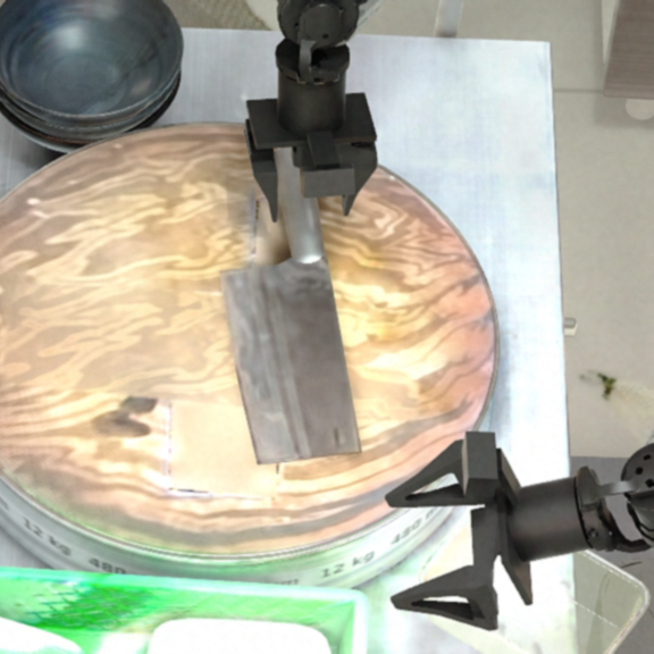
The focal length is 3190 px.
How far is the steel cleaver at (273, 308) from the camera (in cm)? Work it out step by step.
Physical size ≈ 9.5 cm
Opposite edges: (226, 317), (334, 297)
Size in the image = √((334 - 226)² + (317 - 297)²) = 110 px
Distance = focal length · physical size / size in the image = 3190 · 9.5 / 110 = 275.5 cm
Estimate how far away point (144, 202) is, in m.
2.809
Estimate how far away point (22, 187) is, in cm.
281.6
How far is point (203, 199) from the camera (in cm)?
281.3
